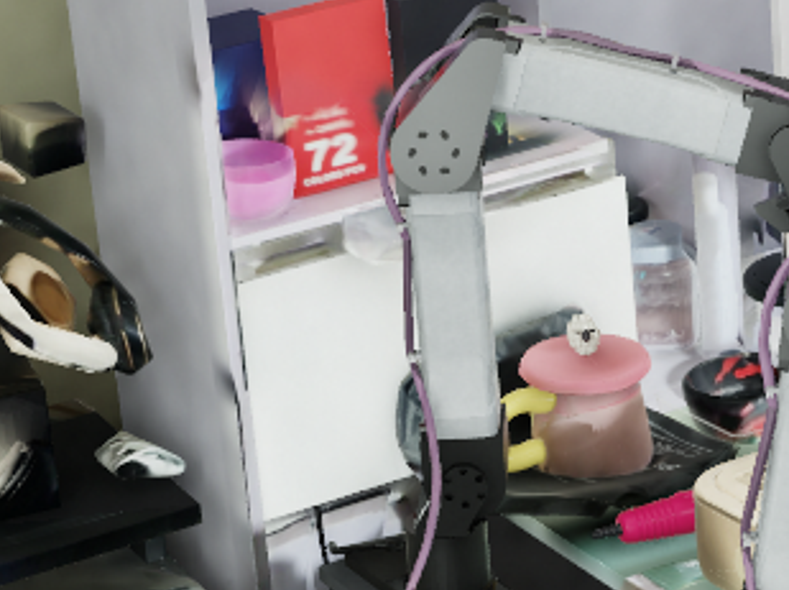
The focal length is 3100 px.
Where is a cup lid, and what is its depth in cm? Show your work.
Position in the image: (598, 361)
Opposite edges: (523, 355), (650, 355)
Span in pixels = 650 - 523 = 127 px
Real span ~ 10.6 cm
Distance from the camera = focal length * real span / span in pixels = 3100 * 10.6 / 127 = 258.7 cm
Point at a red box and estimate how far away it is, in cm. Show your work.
Position in the image: (317, 98)
Opposite edges: (320, 2), (343, 183)
Span in pixels = sqrt((343 - 320)**2 + (183 - 2)**2) = 182 px
Real span ~ 15.3 cm
Distance from the camera = focal length * real span / span in pixels = 3100 * 15.3 / 182 = 260.6 cm
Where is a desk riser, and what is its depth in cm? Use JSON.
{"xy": [116, 506], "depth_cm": 257.0}
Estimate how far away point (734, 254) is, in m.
2.762
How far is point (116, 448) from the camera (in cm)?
261.8
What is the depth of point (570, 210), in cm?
264.3
